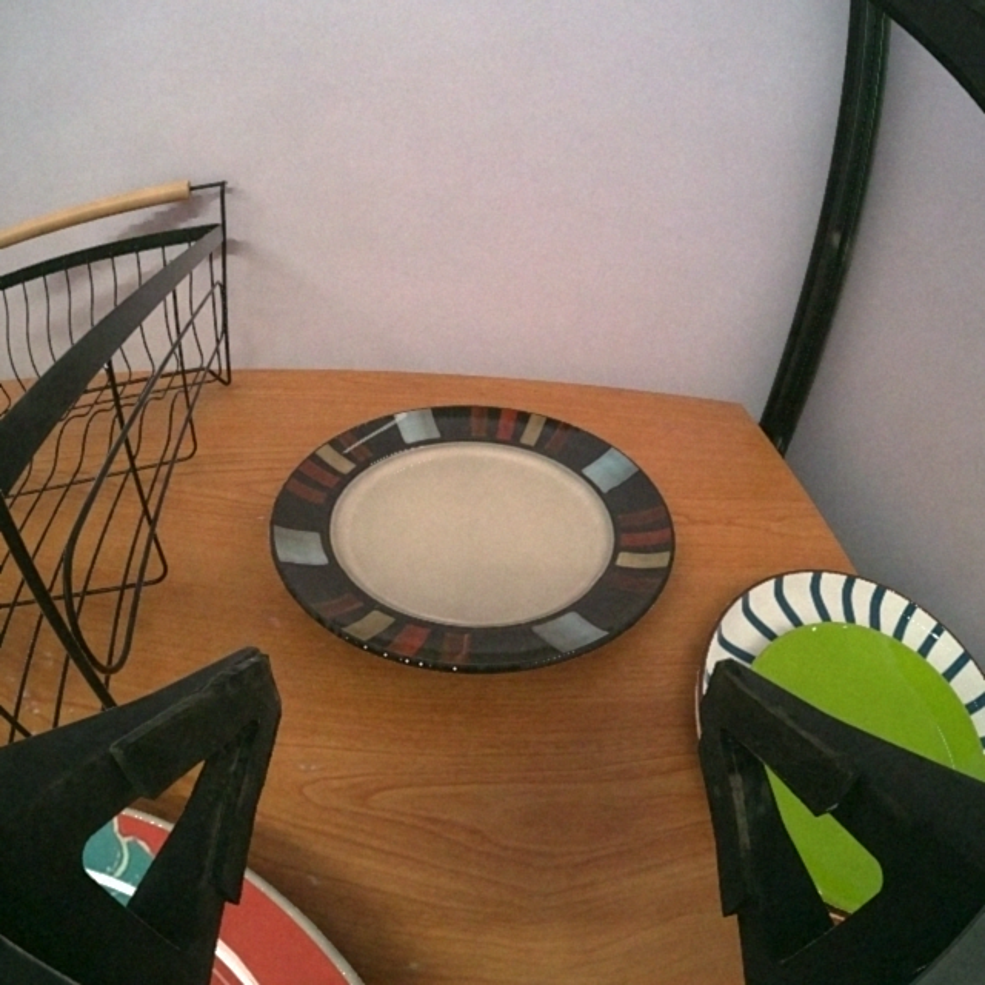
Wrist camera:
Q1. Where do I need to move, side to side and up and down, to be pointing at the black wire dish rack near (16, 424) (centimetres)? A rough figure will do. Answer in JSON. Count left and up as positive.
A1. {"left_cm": 12, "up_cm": 6}

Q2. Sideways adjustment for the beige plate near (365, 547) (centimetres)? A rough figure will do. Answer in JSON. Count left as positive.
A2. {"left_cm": 7}

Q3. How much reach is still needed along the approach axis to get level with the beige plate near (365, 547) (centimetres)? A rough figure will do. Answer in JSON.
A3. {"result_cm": 16}

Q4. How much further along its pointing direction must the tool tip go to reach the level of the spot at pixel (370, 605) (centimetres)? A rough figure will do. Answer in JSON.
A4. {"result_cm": 11}

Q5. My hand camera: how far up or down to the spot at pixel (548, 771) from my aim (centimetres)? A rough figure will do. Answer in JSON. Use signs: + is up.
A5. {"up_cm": -10}

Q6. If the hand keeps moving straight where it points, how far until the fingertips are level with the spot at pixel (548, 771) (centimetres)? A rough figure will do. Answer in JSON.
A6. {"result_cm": 5}

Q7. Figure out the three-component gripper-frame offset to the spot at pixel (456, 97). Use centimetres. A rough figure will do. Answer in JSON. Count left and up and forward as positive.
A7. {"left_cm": 3, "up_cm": 24, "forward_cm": 35}

